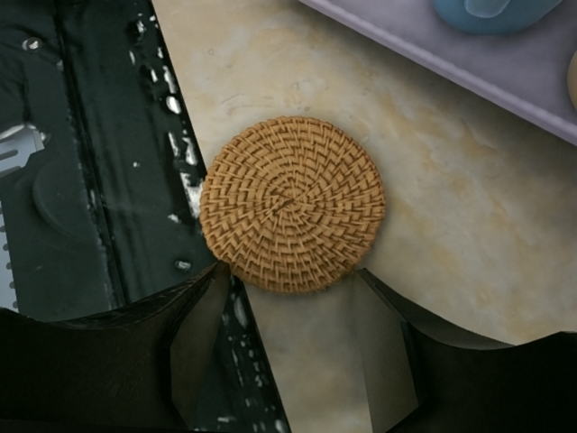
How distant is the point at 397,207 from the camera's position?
164 millimetres

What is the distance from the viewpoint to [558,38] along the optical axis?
146 millimetres

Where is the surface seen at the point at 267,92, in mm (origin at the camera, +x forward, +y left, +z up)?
(179, 13, 74)

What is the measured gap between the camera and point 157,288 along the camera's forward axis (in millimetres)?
160

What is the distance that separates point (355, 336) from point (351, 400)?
30 mm

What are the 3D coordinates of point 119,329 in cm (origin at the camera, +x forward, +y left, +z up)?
(6.6, 3.7, -2.5)

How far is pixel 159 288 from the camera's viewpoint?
0.524 ft

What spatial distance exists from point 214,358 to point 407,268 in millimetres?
110

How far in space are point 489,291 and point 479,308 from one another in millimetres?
10

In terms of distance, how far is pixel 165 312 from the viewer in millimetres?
88

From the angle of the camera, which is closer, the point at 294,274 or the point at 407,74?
the point at 294,274

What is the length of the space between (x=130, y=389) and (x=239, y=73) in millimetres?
169

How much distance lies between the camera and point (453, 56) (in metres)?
0.151

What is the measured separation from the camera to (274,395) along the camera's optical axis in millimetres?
148

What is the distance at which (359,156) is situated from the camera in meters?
0.163

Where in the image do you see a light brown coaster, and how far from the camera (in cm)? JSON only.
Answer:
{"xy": [291, 235], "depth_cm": 15.6}

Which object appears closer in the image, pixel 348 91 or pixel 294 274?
pixel 294 274
